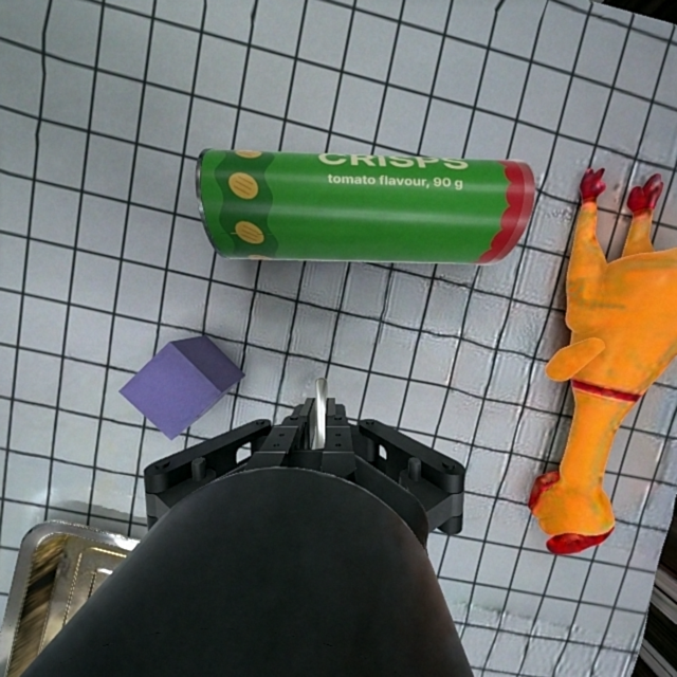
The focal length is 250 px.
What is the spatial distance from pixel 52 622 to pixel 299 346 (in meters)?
0.36

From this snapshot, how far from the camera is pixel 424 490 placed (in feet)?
0.31

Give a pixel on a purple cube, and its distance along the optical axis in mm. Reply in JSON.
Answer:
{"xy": [161, 399], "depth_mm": 173}

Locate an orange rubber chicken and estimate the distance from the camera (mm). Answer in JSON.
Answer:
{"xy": [622, 352], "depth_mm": 186}

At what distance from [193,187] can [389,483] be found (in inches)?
10.19

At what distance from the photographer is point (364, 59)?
0.20 m

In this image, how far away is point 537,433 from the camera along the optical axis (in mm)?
240

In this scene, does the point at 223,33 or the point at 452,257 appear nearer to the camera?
the point at 452,257

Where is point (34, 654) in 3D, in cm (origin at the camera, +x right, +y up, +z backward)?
(-29.7, -30.8, -24.0)

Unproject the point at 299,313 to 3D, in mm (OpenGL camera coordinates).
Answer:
(-35, 22, -221)

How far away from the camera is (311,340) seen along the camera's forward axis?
0.735ft

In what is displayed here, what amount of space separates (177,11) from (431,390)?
14.96 inches

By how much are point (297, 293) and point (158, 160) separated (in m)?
0.16

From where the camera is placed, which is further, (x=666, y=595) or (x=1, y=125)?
(x=666, y=595)

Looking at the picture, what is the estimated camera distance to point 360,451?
0.13 meters

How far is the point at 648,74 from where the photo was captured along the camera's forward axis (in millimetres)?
212

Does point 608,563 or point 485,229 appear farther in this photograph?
point 608,563

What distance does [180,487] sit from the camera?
0.10m

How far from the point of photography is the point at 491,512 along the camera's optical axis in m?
0.25
